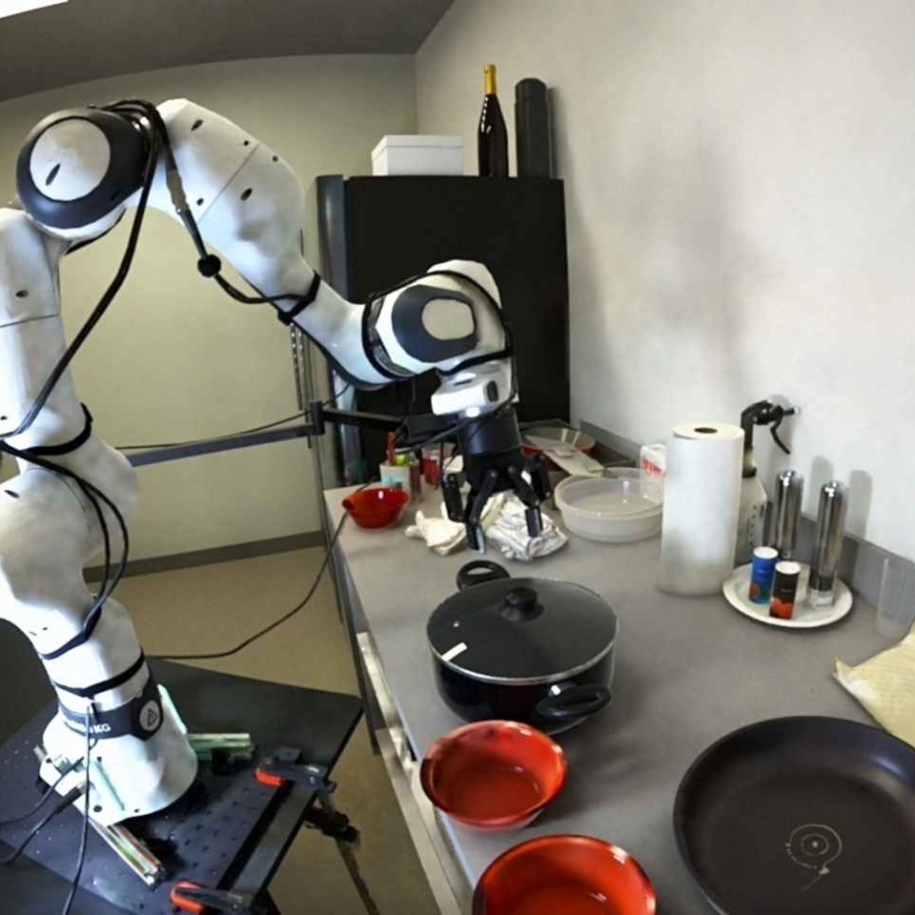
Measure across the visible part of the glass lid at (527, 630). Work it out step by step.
Physical size ≈ 24.3 cm
Edges: (426, 630), (617, 630)
Size in pixels = 617 − 426 = 191 px
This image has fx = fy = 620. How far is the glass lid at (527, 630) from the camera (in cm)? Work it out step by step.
Distance from the camera = focal length × physical size ÷ size in pixels = 620 × 24.3 ÷ 191 = 78.9 cm
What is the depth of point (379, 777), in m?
1.768
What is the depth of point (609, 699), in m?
0.620
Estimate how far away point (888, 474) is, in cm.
87.8
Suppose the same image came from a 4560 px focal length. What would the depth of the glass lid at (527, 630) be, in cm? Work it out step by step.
Distance from the camera = focal length × physical size ÷ size in pixels = 4560 × 24.3 ÷ 191 = 580.1 cm
